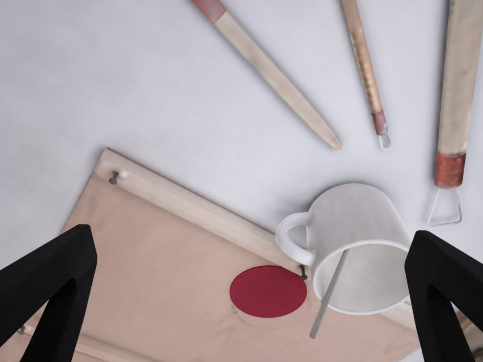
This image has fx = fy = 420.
> need to line the fingers up with the red round coaster @ 281,299, which way, left or right?
right
> What is the distance between the camera and the metal spoon @ 321,312? (Unit: centimetres) Digits only.
35.6
> Is the metal spoon @ 321,312 right of the gripper or left of it?
right
> Find the left/right offset of the spot at pixel 385,228 relative to the tips of the gripper. (Unit: centimetres)
right 10.8
> how far do I still have to push forward to be even with the red round coaster @ 281,299
(Unit: centimetres) Digits only.
23.4
> how far left or right do the fingers have to go to be in line with the spot at pixel 452,20
(Unit: centimetres)
right 14.3
